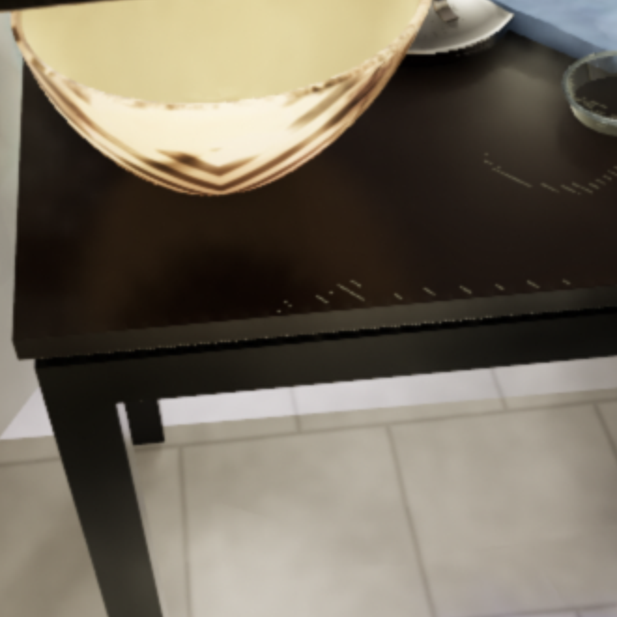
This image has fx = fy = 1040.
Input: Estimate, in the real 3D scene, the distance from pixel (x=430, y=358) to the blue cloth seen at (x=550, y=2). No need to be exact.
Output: Roughly 14 inches
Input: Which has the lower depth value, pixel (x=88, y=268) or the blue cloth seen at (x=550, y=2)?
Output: Pixel (x=88, y=268)
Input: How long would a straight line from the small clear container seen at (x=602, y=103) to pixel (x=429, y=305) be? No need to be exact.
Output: Roughly 11 inches
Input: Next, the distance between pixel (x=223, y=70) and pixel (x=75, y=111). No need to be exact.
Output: Roughly 9 inches
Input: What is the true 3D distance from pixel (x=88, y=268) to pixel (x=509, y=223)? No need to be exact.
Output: Roughly 12 inches
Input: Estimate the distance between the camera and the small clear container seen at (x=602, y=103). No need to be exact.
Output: Roughly 34 inches
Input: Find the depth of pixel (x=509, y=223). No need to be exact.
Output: Roughly 31 inches
